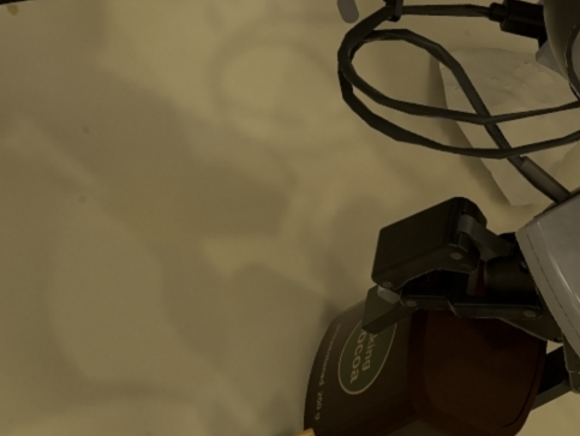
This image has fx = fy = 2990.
Seen from the camera, which is farther off, the point at (x=489, y=64) or the point at (x=350, y=15)?
Answer:
the point at (x=489, y=64)
Checking: how far is the point at (x=486, y=329) from my camera right now, in m? A rough figure will do.
Answer:
about 1.4 metres
Measure the straight-line distance from the point at (x=315, y=411) to the point at (x=350, y=15). Measure in m. A rough figure will do.
Answer:
about 0.3 metres
How far is the point at (x=339, y=321) from where the picture was taken, in m? A rough figure will do.
Answer:
about 1.5 metres
